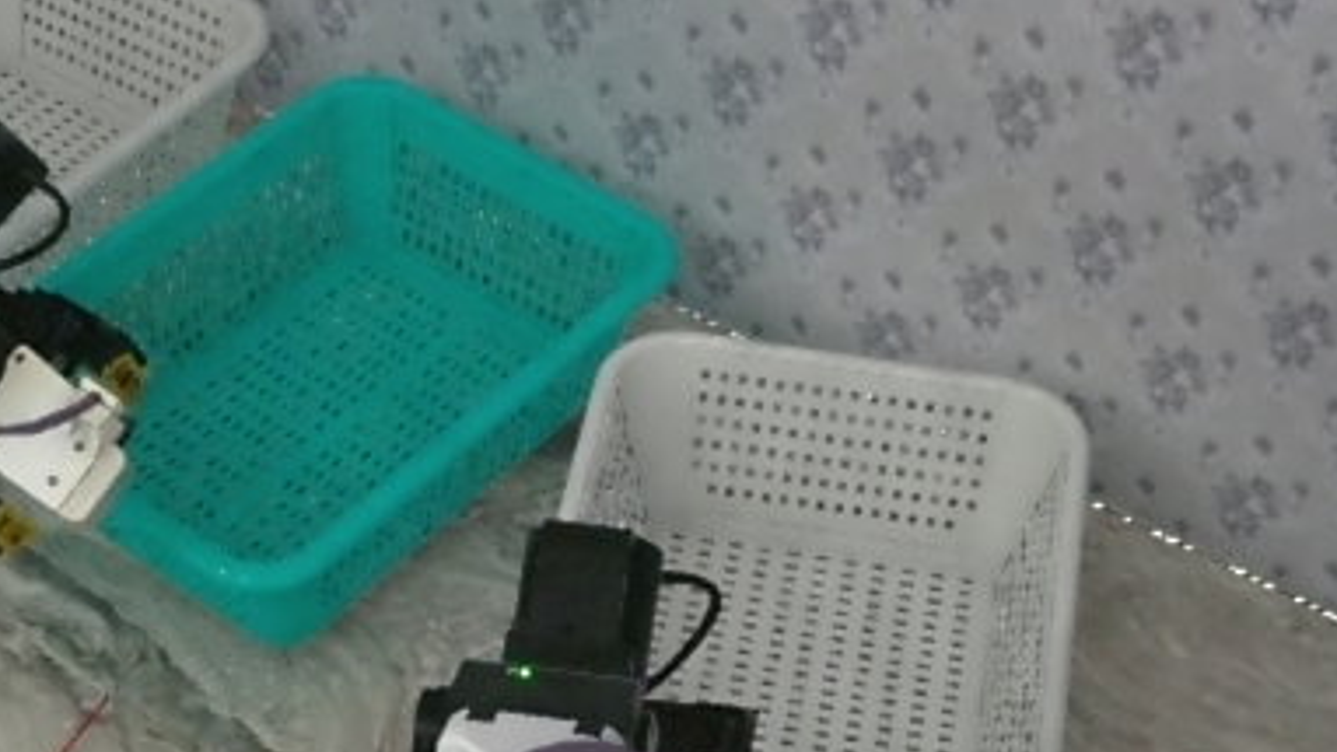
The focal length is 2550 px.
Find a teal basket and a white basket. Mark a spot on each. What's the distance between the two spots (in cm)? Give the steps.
Teal basket: pixel (257, 592), depth ≈ 131.2 cm
White basket: pixel (1020, 585), depth ≈ 135.3 cm
Difference across the image ≈ 39.8 cm
Depth difference = 135.3 - 131.2 = 4.1 cm
Distance = √(difference across the image² + depth difference²) = √(39.8² + 4.1²) = 40.0 cm
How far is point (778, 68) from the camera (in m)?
1.413
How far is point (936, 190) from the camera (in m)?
1.406
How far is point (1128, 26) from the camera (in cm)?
126.5
